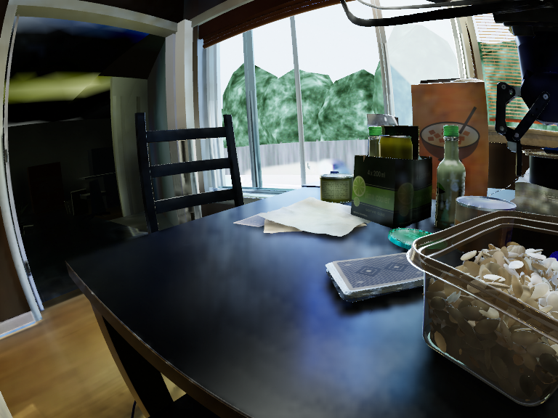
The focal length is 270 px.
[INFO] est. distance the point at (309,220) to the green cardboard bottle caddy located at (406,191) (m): 0.168
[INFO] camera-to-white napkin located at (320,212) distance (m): 0.506
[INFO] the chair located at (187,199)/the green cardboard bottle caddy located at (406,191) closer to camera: green cardboard bottle caddy
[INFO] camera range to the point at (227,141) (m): 1.051
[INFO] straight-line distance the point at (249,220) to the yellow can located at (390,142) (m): 0.285
